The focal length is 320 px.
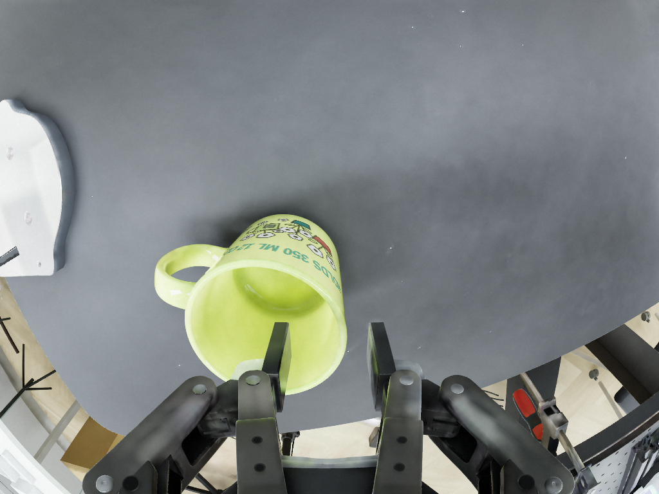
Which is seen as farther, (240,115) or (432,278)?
(432,278)

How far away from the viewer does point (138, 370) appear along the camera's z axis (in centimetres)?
29.0

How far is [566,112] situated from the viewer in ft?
0.660

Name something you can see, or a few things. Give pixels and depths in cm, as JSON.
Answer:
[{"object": "yellow green mug", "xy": [280, 265], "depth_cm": 14.2}]

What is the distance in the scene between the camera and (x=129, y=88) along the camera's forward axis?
0.197m

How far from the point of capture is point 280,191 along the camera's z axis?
0.227m

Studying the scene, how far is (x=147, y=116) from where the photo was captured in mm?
206

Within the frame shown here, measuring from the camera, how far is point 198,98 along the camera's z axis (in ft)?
0.667

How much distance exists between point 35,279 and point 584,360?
206.0 centimetres

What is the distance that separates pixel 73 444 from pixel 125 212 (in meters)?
1.808

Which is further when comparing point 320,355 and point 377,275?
point 377,275

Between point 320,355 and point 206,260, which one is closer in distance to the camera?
point 320,355

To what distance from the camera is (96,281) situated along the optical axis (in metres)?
0.254

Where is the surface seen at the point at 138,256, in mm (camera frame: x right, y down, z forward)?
(-168, 9, 245)

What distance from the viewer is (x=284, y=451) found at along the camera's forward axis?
2.279 feet

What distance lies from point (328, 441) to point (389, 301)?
57.00 inches

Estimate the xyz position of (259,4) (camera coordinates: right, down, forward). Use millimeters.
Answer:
(-51, -176, 180)

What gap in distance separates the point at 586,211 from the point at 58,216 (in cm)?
48.4
